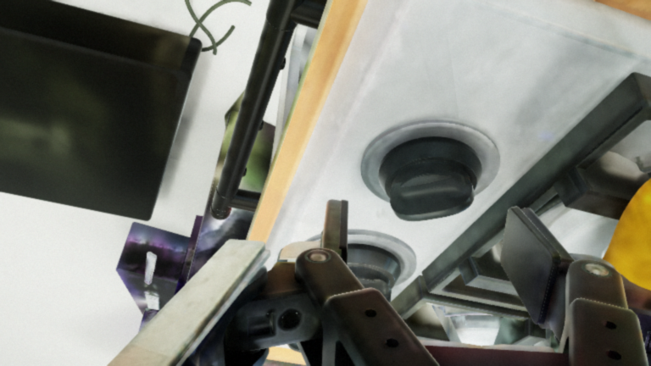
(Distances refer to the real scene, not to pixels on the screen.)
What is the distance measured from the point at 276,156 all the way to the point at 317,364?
0.351 ft

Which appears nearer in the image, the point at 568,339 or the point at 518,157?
the point at 568,339

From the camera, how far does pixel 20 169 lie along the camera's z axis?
101.8cm

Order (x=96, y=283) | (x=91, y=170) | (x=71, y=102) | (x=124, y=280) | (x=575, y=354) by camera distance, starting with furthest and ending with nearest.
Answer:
(x=96, y=283)
(x=124, y=280)
(x=91, y=170)
(x=71, y=102)
(x=575, y=354)

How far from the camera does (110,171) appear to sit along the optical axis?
1.004m

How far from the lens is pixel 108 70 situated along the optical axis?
0.786m

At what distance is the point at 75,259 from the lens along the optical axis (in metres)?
1.555

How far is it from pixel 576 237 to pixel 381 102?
4.18 inches

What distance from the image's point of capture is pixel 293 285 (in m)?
0.119

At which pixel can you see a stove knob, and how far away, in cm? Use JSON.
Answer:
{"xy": [448, 175], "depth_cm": 16.1}

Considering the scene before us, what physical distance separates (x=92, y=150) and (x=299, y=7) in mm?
868

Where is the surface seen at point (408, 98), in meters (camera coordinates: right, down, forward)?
(0.026, -0.027, 0.153)

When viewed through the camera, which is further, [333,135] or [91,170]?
[91,170]

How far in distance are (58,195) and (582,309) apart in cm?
118.5

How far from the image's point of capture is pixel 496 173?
0.176 metres

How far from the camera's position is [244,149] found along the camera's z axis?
0.949 feet

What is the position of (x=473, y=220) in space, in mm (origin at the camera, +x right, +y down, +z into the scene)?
(63, 16, 206)

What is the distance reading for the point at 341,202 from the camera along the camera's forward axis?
159 mm
